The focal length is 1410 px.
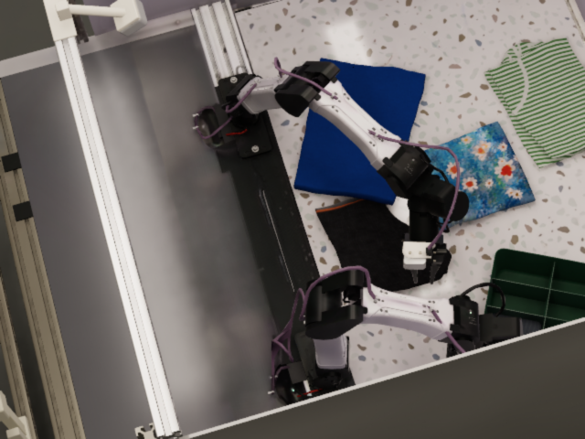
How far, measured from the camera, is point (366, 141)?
103.07 inches

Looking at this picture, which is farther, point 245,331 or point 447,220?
point 245,331

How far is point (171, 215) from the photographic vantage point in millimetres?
2964

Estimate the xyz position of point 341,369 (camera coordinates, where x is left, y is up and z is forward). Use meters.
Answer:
(-0.092, -0.280, 2.653)

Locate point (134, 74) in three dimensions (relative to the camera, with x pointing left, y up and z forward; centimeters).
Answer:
(34.6, 31.8, 310.7)

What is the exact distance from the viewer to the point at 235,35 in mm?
3136

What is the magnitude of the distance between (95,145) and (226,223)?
1034 millimetres

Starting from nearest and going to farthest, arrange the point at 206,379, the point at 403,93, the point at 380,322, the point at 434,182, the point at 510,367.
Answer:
1. the point at 510,367
2. the point at 380,322
3. the point at 434,182
4. the point at 206,379
5. the point at 403,93

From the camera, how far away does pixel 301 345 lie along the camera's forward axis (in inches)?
111.11

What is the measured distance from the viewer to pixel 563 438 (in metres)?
2.47

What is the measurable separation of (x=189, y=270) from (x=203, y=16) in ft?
2.00

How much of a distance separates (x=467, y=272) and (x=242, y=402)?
1.735 feet

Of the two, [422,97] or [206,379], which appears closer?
[206,379]

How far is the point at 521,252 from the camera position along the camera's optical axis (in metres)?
2.80

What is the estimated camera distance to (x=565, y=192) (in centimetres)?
293.9

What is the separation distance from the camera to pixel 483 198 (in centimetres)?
292.8

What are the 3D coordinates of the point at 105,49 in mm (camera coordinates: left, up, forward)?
(415, 376, 3137)

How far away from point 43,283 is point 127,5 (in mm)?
1036

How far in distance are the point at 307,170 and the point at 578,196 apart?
0.56m

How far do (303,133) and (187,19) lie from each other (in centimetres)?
38.7

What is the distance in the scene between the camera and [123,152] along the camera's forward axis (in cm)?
303.1

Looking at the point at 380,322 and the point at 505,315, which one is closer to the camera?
the point at 380,322

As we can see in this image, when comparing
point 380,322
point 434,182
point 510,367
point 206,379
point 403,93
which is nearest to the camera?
point 510,367
